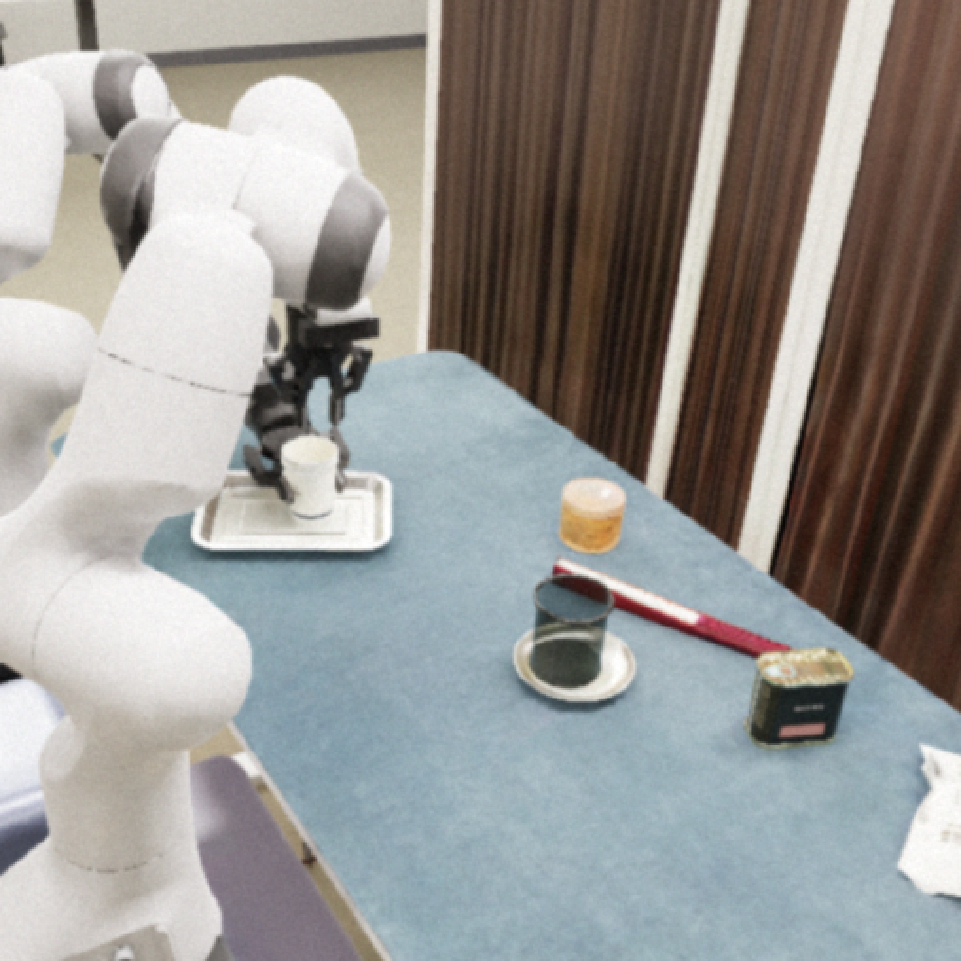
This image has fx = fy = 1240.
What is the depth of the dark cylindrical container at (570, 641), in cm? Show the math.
Physical span ≈ 12.8 cm
Edges: (568, 687), (575, 574)
Span in pixels = √((575 - 568)² + (687 - 574)²) = 113 px
Depth = focal length · physical span / span in pixels = 1240 · 12.8 / 113 = 140.5 cm
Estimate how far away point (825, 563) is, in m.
1.816
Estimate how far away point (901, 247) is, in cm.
156.3
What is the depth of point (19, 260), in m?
1.272
